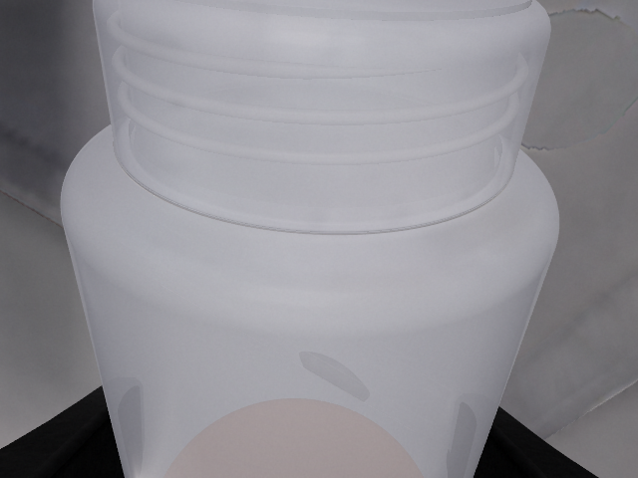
Find the distance between the point at column 71, row 306 and the camera.
1. 19 centimeters
2. 40 centimeters
3. 4 centimeters
4. 9 centimeters
Answer:
1. 19 centimeters
Tell me the distance from the viewpoint to the point at column 21, row 172.
1. 30 centimeters
2. 62 centimeters
3. 14 centimeters
Answer:
3. 14 centimeters
For the log: distance between the point at column 636, row 119 and the point at column 497, row 429?
1. 3 centimeters
2. 6 centimeters
3. 4 centimeters
Answer:
2. 6 centimeters
How far is the point at column 635, row 437 from where the picture was taken?
1. 14 centimeters
2. 28 centimeters
Answer:
1. 14 centimeters
At what distance from the camera does the point at column 497, row 429 appear?
1. 20 centimeters
2. 10 centimeters
Answer:
2. 10 centimeters
Along the viewing direction, how far away is the point at column 636, row 119?
1. 13 centimeters
2. 9 centimeters
Answer:
2. 9 centimeters
Give the depth of the point at column 38, row 147 relative to the camera.
1. 14 centimeters
2. 32 centimeters
3. 47 centimeters
4. 21 centimeters
Answer:
1. 14 centimeters
Please give distance of the point at column 518, row 416 from the point at column 38, row 147.
1. 29 centimeters
2. 58 centimeters
3. 15 centimeters
4. 114 centimeters
Answer:
3. 15 centimeters
